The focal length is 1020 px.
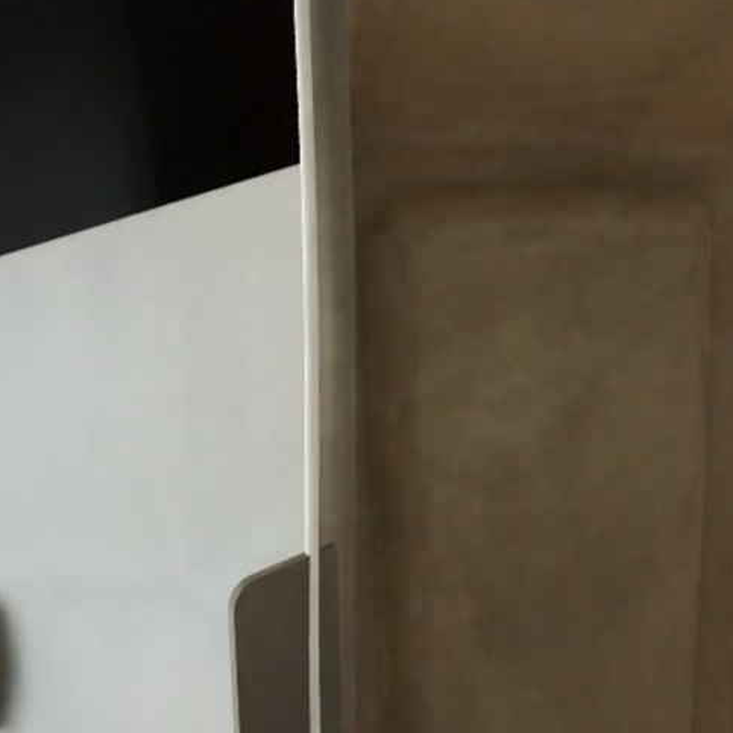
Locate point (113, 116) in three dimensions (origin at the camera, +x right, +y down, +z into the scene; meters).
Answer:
(-0.167, -0.166, 0.682)

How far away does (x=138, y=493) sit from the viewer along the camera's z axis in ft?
1.19

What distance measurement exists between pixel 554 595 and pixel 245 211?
20.1 centimetres

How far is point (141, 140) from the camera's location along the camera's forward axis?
0.67 meters

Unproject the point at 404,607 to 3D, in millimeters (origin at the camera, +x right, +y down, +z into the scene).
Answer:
(5, 29, 125)

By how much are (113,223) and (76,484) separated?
0.325 ft

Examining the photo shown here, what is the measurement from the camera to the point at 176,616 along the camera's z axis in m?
0.36

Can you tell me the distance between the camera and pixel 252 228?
31.7 cm

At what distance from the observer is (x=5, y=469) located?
1.312 ft

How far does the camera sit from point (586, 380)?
0.14 meters

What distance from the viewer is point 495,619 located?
0.14m

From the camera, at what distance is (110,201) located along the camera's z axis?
69.5 cm

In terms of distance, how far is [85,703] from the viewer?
397 millimetres

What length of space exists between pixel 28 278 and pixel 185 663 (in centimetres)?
14.9

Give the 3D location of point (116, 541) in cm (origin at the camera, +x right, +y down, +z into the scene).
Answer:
(-9.0, 6.3, 37.3)
